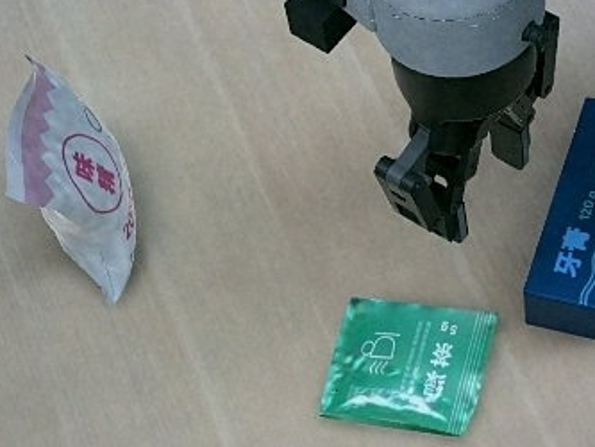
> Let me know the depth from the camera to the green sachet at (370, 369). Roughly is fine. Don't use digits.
four feet
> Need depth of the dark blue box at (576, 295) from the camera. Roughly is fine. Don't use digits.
four feet
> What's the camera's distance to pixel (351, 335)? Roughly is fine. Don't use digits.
four feet
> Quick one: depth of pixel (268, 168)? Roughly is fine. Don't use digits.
five feet
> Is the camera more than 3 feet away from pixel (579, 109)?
yes
